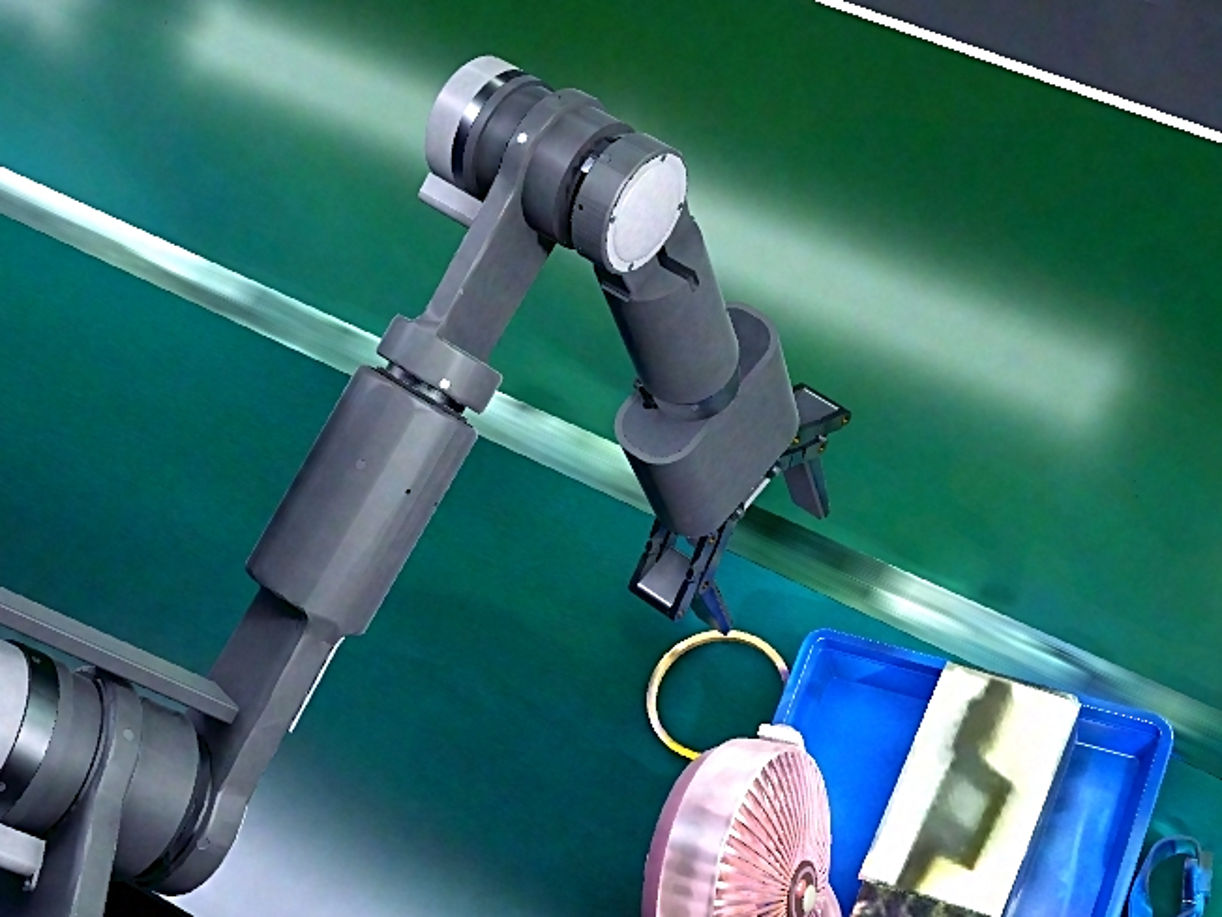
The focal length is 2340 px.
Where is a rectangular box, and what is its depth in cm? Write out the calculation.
Location: (956, 797)
Edge pixels: (903, 766), (1038, 817)
Apparent size = √((1038 − 903)² + (817 − 766)²) = 144 px
Real size ≈ 7.5 cm
Depth = focal length × real size ÷ apparent size = 2340 × 7.5 ÷ 144 = 121.9 cm
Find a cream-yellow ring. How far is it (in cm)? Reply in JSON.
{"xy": [771, 651], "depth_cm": 137.5}
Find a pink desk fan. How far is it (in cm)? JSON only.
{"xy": [756, 822], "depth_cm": 117.6}
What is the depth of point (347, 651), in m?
1.443
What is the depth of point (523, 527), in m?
1.452
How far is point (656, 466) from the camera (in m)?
1.082
